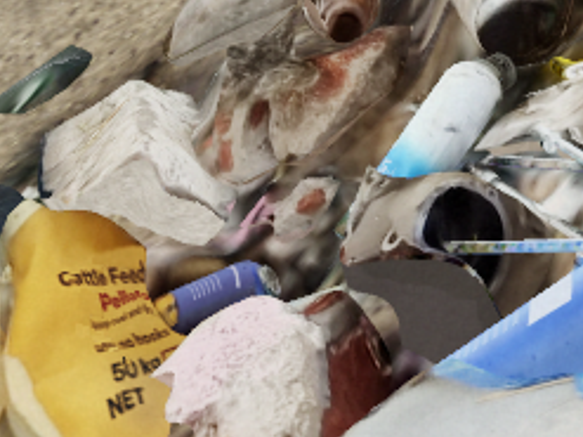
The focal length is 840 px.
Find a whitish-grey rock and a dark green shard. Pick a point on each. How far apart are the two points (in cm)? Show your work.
Whitish-grey rock: at (112, 140), depth ~ 84.6 cm
Dark green shard: at (15, 105), depth ~ 112.7 cm
Offset across the image ~ 21.8 cm
Depth offset = 112.7 - 84.6 = 28.1 cm
Straight-line distance = sqrt(offset across the image**2 + depth offset**2) = sqrt(21.8**2 + 28.1**2) = 35.6 cm
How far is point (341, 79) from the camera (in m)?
0.856
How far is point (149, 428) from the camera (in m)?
0.682
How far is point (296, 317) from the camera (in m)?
0.626
